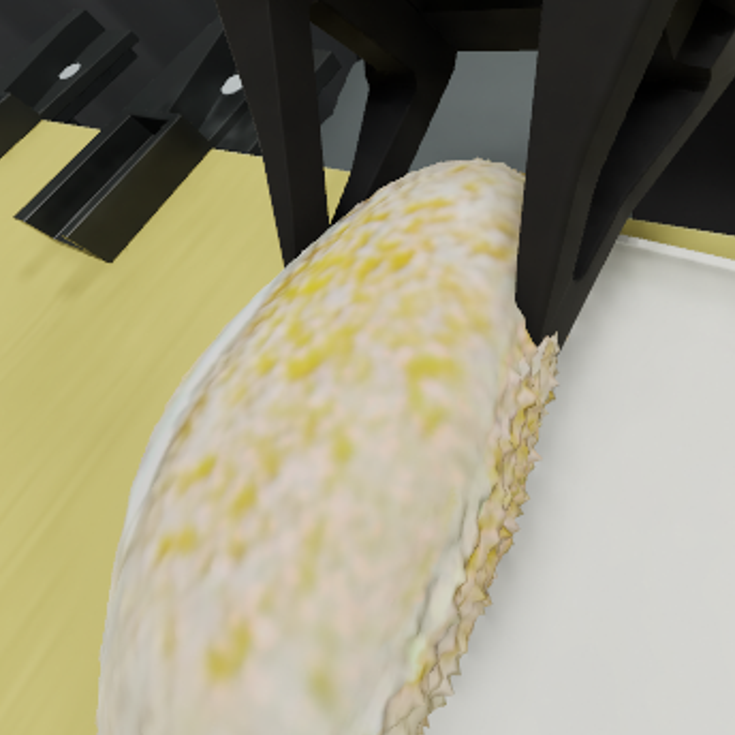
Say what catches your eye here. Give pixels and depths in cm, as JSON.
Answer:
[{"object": "bun", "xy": [345, 620], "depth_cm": 7.2}]

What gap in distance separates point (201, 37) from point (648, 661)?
0.363m

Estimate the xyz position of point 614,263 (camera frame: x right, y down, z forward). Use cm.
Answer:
(7.7, -3.3, 14.4)

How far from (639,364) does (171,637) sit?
0.116m

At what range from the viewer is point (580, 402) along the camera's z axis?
0.460 feet

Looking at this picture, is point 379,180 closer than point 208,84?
Yes

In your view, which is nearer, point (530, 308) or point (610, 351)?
point (530, 308)

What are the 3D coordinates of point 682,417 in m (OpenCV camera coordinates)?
(0.082, 0.013, 0.124)

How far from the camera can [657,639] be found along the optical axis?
11.6cm

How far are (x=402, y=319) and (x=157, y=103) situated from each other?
0.282 m

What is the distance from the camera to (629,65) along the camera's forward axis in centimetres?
5.5

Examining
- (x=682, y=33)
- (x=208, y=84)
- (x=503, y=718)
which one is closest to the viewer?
(x=682, y=33)

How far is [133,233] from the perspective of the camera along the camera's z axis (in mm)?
288

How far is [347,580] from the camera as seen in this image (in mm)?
72

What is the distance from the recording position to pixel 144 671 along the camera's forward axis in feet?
0.262

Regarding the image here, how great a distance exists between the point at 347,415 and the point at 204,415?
22mm

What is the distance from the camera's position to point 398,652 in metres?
0.073

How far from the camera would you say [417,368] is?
0.248ft
